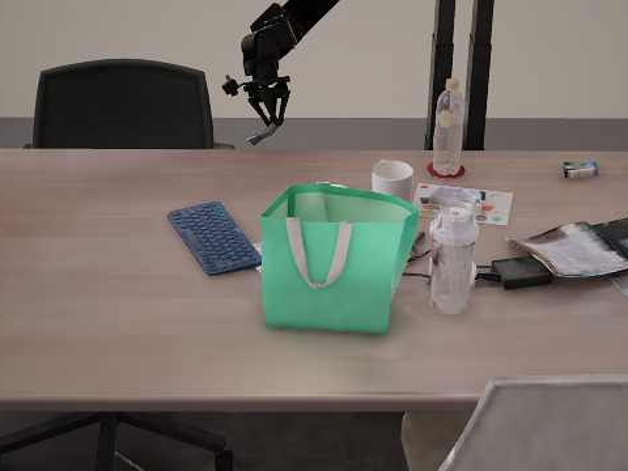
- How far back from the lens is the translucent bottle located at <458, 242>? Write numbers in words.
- Ten feet
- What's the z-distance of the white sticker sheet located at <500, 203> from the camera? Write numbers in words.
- Twelve feet
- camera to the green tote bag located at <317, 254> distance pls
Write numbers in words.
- Ten feet
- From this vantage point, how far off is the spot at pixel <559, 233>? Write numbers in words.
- Eleven feet
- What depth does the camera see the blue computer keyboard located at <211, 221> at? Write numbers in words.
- Eleven feet
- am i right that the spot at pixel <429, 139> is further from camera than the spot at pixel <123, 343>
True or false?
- True
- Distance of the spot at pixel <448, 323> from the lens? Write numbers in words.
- Ten feet
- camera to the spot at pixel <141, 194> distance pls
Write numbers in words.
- Twelve feet
